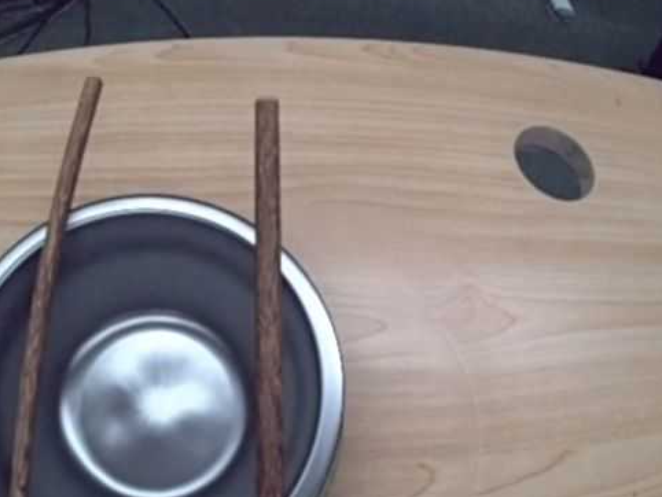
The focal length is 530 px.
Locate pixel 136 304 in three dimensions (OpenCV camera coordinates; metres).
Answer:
(-0.079, 0.022, 0.205)

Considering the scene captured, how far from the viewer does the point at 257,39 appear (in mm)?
297

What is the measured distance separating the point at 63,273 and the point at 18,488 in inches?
3.25

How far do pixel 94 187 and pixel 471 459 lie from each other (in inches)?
8.44

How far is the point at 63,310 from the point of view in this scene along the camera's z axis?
18.7 cm

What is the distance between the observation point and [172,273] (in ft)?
0.648

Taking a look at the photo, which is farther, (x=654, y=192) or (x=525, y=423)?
(x=654, y=192)

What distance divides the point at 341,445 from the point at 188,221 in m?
0.103

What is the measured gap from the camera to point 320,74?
0.939ft

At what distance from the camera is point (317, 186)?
252 millimetres

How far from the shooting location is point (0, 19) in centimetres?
122.6

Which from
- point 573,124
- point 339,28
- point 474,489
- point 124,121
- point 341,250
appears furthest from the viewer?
point 339,28

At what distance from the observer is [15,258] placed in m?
0.166

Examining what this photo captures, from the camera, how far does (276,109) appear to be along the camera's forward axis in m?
0.154

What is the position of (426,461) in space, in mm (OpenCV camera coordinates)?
(39, 85, 198)

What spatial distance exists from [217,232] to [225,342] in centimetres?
5.0

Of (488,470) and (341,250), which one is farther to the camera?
(341,250)
